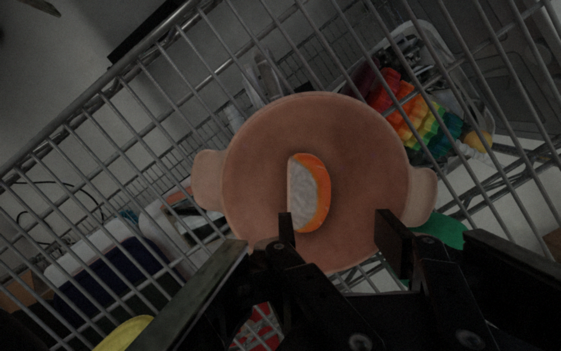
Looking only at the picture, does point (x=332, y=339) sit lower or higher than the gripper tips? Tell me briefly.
Point (x=332, y=339) is lower in the picture.

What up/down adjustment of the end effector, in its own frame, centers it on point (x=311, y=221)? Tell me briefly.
Move 14 mm down.

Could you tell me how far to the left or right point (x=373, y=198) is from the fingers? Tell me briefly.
Just about 40 mm right.

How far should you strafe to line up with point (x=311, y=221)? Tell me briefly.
8 mm left, roughly.

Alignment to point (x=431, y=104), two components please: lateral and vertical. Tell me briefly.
Move 86 mm right and 69 mm up.

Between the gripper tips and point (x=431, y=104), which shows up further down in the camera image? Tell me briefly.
In the camera image, the gripper tips appear further down.

